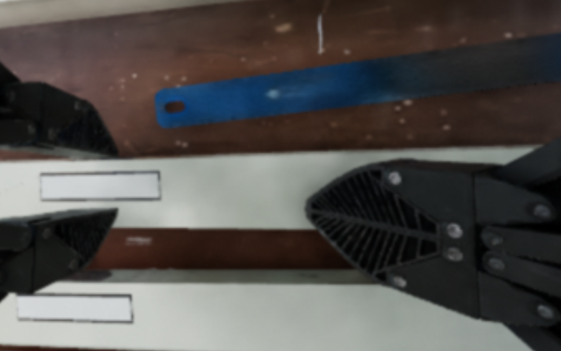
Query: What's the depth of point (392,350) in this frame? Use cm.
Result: 20.8 cm.
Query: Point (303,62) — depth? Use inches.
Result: 7.9 in from the camera.
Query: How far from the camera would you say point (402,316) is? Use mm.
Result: Looks like 206 mm.
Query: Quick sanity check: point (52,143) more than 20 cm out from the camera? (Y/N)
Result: N
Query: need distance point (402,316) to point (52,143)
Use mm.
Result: Best guess: 190 mm.
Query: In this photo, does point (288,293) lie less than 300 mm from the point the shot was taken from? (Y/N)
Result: Y
